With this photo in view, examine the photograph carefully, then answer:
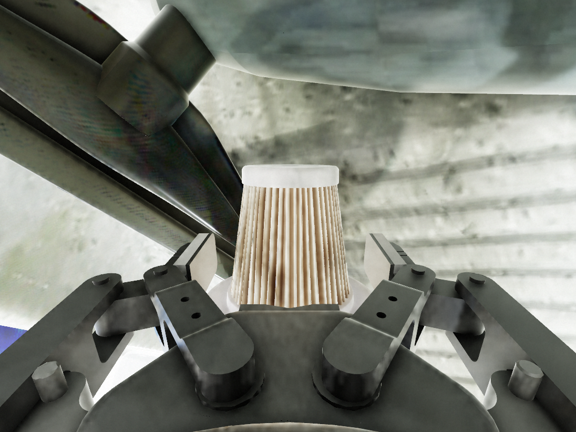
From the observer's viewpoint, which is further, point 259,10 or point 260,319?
point 259,10

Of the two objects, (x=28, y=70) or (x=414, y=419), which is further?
(x=28, y=70)

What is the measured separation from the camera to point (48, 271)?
8.48 inches

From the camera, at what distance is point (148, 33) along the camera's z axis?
134 millimetres

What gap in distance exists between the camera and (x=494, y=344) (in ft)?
0.25

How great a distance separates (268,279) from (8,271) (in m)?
0.20

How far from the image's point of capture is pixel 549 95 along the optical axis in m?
0.12

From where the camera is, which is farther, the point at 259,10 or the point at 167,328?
the point at 259,10

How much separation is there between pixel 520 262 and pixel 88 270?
30.6cm

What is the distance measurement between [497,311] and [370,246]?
0.206ft

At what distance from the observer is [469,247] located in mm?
165

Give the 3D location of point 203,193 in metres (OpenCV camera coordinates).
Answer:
(-0.050, -0.013, 0.169)

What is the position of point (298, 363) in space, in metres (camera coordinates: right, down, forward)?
(0.003, 0.035, 0.065)

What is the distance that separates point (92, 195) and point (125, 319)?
7.6 cm

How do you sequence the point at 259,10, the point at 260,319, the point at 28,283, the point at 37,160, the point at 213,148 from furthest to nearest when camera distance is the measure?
the point at 28,283 → the point at 213,148 → the point at 37,160 → the point at 259,10 → the point at 260,319

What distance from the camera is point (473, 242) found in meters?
0.16

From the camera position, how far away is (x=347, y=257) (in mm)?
198

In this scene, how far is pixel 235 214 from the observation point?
188 mm

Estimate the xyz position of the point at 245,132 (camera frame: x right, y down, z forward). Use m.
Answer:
(-0.028, -0.055, 0.192)

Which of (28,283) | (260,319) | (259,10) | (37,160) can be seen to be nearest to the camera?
(260,319)

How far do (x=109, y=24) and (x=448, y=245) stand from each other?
20.9 cm

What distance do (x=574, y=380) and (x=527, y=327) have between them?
0.02m

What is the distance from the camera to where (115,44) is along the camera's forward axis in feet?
0.45
